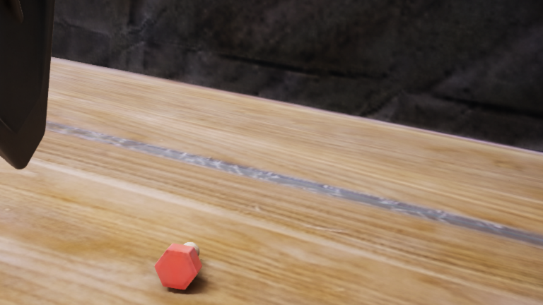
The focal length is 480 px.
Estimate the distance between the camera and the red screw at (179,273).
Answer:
10.5 inches
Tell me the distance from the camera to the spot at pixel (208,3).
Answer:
27.4 inches
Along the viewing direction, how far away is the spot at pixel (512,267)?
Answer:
13.2 inches
